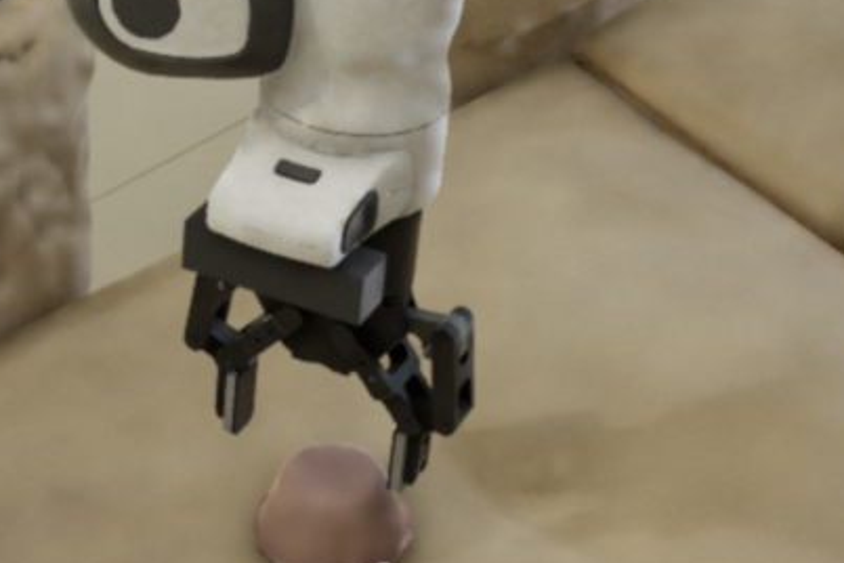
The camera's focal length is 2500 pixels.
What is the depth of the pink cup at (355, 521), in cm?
125.8
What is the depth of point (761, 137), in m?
1.50
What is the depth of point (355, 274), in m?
1.10
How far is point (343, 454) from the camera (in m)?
1.27
